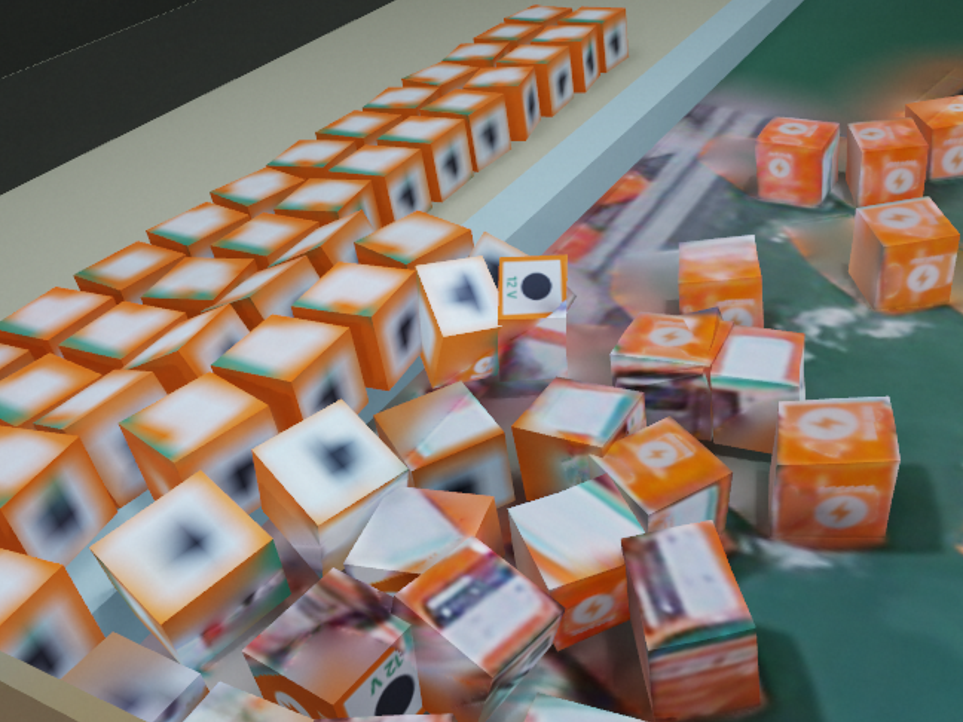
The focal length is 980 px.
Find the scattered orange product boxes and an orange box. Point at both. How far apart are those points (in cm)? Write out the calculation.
Scattered orange product boxes: pixel (419, 520), depth ≈ 39.0 cm
Orange box: pixel (673, 596), depth ≈ 34.2 cm
Offset in the image plane ≈ 9.8 cm
Depth offset = 39.0 - 34.2 = 4.8 cm
Distance = sqrt(offset in the image plane^2 + depth offset^2) = sqrt(9.8^2 + 4.8^2) = 10.9 cm
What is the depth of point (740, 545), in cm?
42.2
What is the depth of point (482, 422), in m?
0.440
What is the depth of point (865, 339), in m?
0.536
